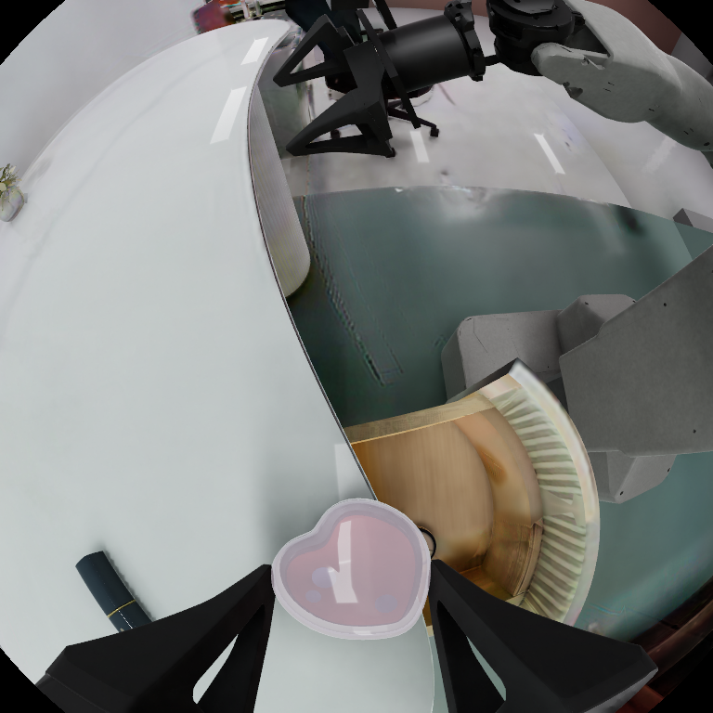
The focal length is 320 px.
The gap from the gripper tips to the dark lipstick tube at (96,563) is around 15.9 cm.
